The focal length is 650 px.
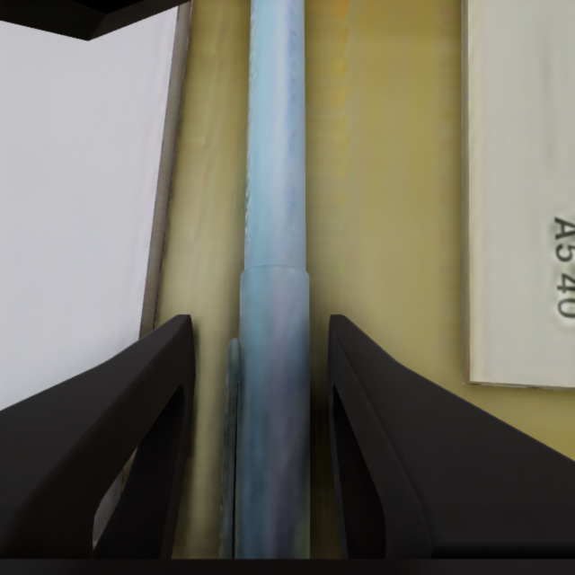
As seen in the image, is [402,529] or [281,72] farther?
[281,72]

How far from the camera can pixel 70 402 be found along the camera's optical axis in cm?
7.8

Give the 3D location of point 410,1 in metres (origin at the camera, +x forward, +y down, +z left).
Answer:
(0.154, -0.067, -0.029)

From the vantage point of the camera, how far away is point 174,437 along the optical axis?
115mm

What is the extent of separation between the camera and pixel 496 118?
139 mm

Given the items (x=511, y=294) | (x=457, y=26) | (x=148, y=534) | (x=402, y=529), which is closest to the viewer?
(x=402, y=529)

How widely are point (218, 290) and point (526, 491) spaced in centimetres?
9.0

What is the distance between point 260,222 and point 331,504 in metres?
0.057

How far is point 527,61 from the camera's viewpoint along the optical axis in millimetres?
143

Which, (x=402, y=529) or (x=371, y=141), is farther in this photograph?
(x=371, y=141)

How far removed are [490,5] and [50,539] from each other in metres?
0.139

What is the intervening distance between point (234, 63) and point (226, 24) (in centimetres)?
1.0

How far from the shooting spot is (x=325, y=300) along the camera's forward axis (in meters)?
0.137

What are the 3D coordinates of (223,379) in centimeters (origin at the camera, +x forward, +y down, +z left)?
(13.4, 1.9, 1.3)

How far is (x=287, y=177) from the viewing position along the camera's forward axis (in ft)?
0.428

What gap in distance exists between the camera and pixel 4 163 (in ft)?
0.421

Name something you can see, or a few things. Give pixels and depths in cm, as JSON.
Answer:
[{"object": "light blue pen", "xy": [268, 197], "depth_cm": 12.9}]

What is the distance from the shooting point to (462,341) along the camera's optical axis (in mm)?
135
